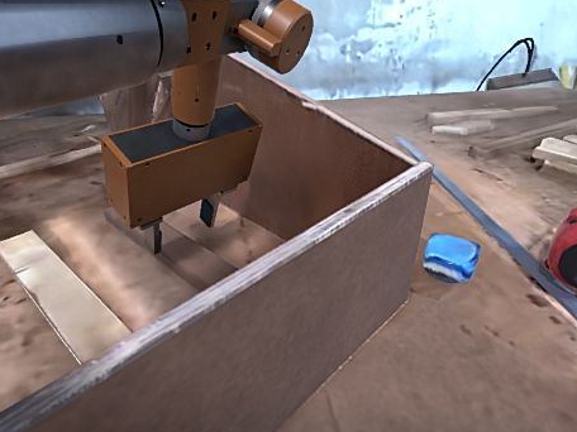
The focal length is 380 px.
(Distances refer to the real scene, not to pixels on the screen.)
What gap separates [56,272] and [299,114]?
1.176 feet

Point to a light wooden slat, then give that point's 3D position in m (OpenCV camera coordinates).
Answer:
[99,331], at (-0.195, 0.122, 0.393)

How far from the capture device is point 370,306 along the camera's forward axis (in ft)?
1.20

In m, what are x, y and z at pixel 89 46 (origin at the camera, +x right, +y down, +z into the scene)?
(-0.079, -0.067, 0.158)

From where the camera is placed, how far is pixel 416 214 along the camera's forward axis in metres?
0.37

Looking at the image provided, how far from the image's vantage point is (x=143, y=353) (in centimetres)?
18.2

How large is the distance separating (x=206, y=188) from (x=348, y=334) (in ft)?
0.73

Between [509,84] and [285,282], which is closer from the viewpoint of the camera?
[285,282]

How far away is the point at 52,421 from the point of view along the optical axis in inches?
6.27

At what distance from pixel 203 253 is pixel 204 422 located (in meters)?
0.29

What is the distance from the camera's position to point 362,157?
0.40m

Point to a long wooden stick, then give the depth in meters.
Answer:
(509, 144), 0.824 meters

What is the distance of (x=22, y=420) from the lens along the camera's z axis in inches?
5.98

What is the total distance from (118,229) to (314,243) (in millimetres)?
443

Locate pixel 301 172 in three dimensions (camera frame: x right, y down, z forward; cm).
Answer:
(1.8, -5.3, 48.1)

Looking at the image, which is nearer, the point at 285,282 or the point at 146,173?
the point at 285,282

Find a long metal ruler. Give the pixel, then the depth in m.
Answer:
(490, 225), 0.576 m

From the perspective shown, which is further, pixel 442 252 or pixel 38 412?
pixel 442 252

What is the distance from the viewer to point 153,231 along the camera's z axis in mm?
441

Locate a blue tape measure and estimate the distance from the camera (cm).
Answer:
(457, 255), 46.2 cm

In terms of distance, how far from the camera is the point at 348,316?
33.7 cm
